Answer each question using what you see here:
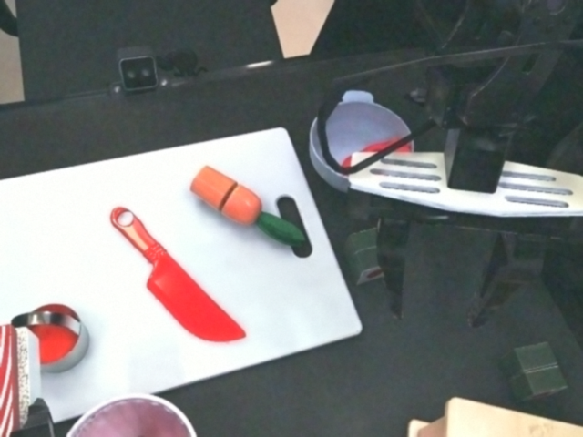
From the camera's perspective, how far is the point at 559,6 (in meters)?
0.244

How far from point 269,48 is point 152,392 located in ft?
2.259

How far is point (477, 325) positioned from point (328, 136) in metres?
0.335

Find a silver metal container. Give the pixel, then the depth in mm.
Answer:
(55, 319), 443 mm

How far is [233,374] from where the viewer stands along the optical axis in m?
0.507

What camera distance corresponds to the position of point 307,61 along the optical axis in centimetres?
73.2

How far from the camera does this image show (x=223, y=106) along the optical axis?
2.214ft

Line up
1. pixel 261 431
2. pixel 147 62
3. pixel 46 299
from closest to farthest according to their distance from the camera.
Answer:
pixel 261 431, pixel 46 299, pixel 147 62

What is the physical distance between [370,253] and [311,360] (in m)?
0.123

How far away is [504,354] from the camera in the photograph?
21.36 inches

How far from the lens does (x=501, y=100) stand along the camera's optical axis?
0.265m

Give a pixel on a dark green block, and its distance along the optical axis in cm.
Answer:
(548, 381), 49.5 cm

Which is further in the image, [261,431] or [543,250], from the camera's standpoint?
[261,431]

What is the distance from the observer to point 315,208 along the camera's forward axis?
60.4cm

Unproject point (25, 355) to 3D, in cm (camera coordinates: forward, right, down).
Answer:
(31.9, -16.1, 8.3)

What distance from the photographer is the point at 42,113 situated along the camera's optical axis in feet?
2.114

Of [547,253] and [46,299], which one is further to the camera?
[547,253]

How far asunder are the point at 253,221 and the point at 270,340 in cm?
12.8

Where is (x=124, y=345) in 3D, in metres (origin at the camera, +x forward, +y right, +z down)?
(0.506, -0.161, 0.122)
